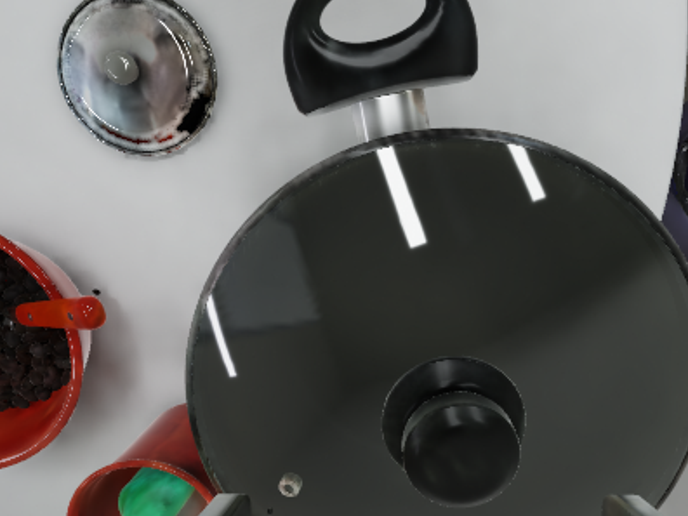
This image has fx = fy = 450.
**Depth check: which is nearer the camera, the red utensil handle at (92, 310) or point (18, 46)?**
red utensil handle at (92, 310)

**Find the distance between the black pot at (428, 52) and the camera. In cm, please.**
18.3

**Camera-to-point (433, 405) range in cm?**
16.6

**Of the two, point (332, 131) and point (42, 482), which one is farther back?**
point (42, 482)

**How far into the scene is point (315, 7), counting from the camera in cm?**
18.3

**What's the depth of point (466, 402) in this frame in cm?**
16.2

